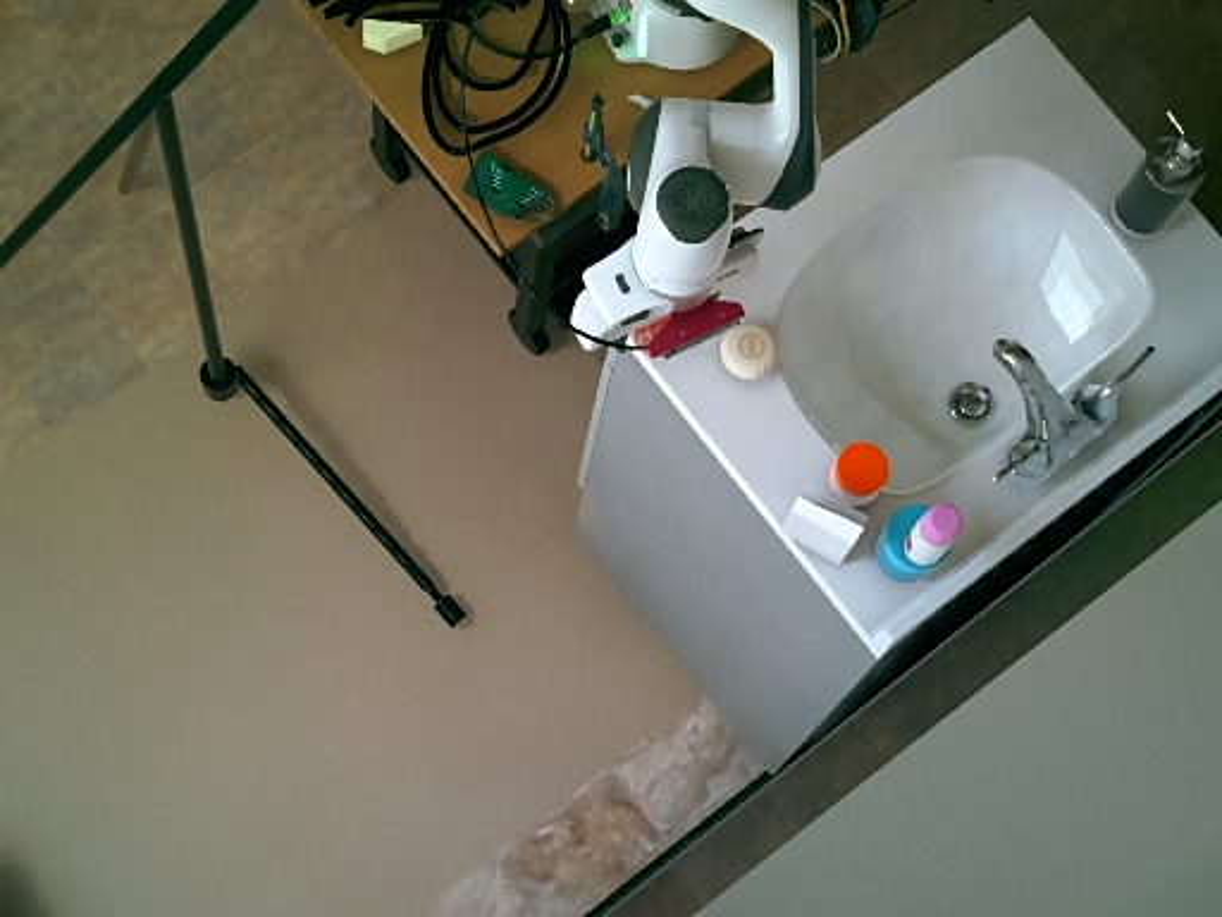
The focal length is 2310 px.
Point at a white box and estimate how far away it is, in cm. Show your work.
Location: (817, 519)
Endpoints: (793, 506), (855, 541)
Size in the image = sqrt((855 - 793)**2 + (541 - 506)**2) = 71 px
Actual size ~ 7.2 cm
Depth = focal length * actual size / size in the image = 2310 * 7.2 / 71 = 234.3 cm
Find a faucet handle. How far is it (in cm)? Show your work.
Location: (1096, 407)
Endpoints: (1085, 415), (1152, 348)
Size in the image = sqrt((1152 - 1085)**2 + (415 - 348)**2) = 95 px
Actual size ~ 9.9 cm
Depth = focal length * actual size / size in the image = 2310 * 9.9 / 95 = 240.7 cm
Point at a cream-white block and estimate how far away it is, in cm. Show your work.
Location: (404, 34)
Endpoints: (363, 35), (414, 40)
Size in the image = sqrt((414 - 363)**2 + (40 - 35)**2) = 51 px
Actual size ~ 6.0 cm
Depth = focal length * actual size / size in the image = 2310 * 6.0 / 51 = 271.8 cm
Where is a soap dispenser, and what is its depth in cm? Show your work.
Location: (1142, 192)
Endpoints: (1133, 170), (1181, 206)
Size in the image = sqrt((1181 - 1133)**2 + (206 - 170)**2) = 60 px
Actual size ~ 6.3 cm
Depth = focal length * actual size / size in the image = 2310 * 6.3 / 60 = 242.6 cm
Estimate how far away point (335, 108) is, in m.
3.48
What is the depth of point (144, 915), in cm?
312.5
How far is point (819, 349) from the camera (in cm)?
256.1
